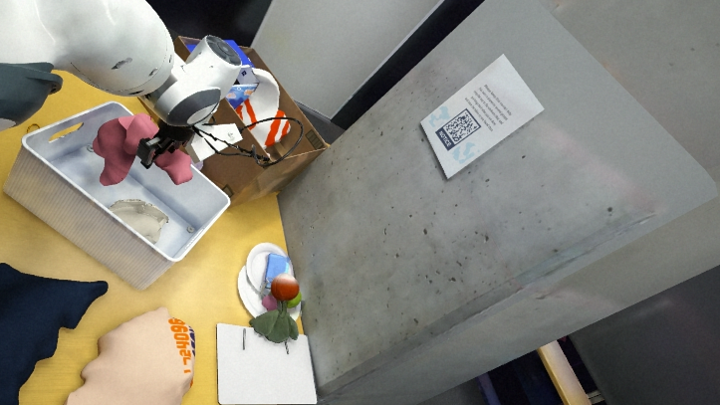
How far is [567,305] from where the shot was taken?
1137 mm

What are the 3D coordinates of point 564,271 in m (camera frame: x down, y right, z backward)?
(0.147, 0.437, -0.883)

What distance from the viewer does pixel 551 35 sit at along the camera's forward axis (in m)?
1.001

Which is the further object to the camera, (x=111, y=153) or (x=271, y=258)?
(x=271, y=258)

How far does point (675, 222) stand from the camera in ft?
2.729

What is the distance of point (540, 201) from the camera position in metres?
0.905

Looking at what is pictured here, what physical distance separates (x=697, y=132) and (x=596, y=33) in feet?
1.056

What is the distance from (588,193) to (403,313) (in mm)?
514

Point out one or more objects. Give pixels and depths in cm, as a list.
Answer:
- pink cloth (119, 148): 92.5 cm
- white plate (256, 269): 127.7 cm
- white board (244, 372): 105.2 cm

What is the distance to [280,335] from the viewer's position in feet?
3.841

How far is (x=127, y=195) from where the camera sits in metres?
1.108

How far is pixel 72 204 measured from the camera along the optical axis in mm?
882

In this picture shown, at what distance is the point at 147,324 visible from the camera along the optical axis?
900mm

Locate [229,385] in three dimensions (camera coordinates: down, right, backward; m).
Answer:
(0.439, -0.312, -1.003)

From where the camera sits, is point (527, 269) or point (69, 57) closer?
point (69, 57)

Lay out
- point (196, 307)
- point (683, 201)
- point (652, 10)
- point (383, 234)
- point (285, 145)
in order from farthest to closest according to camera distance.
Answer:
1. point (285, 145)
2. point (383, 234)
3. point (196, 307)
4. point (652, 10)
5. point (683, 201)

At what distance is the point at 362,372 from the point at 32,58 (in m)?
1.000

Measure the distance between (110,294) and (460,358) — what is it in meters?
0.986
